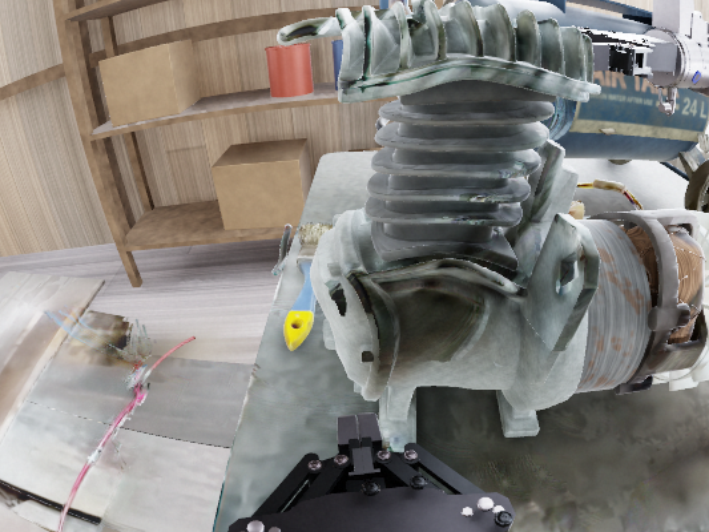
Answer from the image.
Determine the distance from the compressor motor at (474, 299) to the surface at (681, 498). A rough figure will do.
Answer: 22 cm
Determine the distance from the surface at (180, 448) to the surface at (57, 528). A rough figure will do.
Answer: 46 cm
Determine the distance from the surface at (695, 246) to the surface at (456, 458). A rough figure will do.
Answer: 21 cm
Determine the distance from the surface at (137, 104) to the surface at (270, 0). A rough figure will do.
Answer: 70 cm
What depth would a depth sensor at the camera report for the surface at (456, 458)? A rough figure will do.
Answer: 24 cm
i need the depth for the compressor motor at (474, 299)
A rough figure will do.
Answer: 19 cm
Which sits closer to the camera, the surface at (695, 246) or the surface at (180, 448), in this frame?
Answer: the surface at (695, 246)
